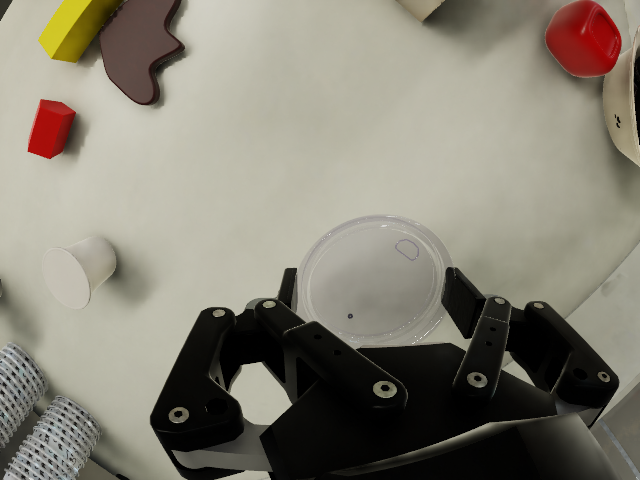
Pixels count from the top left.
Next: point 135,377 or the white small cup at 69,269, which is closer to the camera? the white small cup at 69,269
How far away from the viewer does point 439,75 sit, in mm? 164 mm
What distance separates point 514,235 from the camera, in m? 0.201 m
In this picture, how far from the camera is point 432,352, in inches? 3.5 in
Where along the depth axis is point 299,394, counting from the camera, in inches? 3.7 in
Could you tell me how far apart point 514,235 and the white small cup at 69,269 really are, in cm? 31.9 cm
